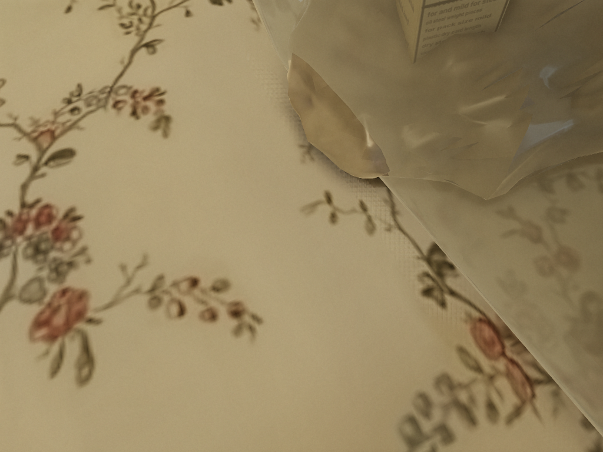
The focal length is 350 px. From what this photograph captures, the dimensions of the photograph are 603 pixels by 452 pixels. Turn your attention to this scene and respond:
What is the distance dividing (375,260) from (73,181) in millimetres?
95

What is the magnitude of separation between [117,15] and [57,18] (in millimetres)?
24

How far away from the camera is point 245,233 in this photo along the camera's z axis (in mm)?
102

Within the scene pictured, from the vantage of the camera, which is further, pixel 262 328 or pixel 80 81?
pixel 80 81

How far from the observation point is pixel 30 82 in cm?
13.3

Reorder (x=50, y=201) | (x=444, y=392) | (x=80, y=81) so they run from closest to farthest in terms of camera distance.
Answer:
(x=444, y=392)
(x=50, y=201)
(x=80, y=81)

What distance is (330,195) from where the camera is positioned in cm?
10.7

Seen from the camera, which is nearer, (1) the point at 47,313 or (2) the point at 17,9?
(1) the point at 47,313

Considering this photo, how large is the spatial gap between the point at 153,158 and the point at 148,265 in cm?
3.6

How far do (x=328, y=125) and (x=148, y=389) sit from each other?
8.2 cm

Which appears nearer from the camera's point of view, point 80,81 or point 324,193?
point 324,193

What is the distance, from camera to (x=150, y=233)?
0.103 metres

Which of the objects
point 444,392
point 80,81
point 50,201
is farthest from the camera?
point 80,81

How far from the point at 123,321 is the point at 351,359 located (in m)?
0.059

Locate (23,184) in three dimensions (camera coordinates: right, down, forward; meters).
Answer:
(-0.086, -0.013, 0.109)

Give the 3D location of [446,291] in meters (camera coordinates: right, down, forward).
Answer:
(0.042, 0.019, 0.101)

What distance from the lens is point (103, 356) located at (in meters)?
0.088

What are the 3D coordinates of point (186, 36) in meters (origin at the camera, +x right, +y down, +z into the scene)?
(-0.046, -0.076, 0.142)

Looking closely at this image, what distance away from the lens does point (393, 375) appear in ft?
0.279

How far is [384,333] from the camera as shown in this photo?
0.089 metres

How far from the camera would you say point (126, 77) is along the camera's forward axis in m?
0.132

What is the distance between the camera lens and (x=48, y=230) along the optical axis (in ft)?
0.336

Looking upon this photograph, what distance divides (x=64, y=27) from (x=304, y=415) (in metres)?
0.173
